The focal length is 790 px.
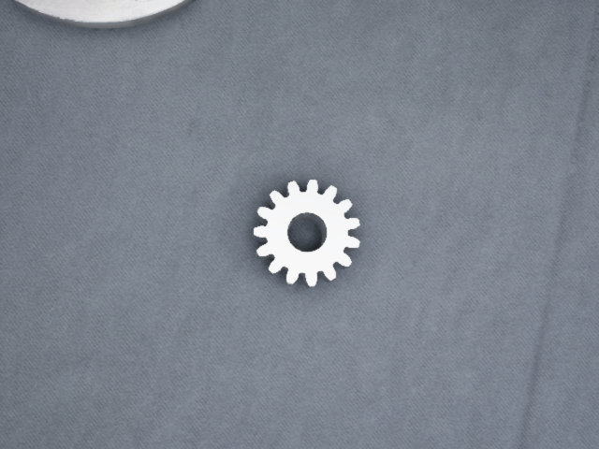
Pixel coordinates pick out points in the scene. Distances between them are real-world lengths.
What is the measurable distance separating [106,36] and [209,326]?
0.13 metres

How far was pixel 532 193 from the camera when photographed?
13.31 inches

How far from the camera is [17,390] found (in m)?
0.32

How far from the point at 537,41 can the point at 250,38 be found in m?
0.12

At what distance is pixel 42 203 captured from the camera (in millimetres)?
330

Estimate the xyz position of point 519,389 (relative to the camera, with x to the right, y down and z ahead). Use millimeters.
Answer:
(92, 69, 330)

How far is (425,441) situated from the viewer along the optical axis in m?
0.33

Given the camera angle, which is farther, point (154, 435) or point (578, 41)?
point (578, 41)

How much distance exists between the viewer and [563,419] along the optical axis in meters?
0.33

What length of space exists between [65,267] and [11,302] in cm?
2.6

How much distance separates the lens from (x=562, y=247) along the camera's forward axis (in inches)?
13.24

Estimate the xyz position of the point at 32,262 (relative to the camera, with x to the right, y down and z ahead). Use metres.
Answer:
(-0.111, 0.016, 0.327)

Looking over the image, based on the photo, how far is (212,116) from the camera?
0.34 meters

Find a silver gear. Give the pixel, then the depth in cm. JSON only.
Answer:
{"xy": [279, 216], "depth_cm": 30.7}

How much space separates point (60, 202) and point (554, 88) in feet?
0.71

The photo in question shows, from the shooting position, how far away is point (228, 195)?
333 mm
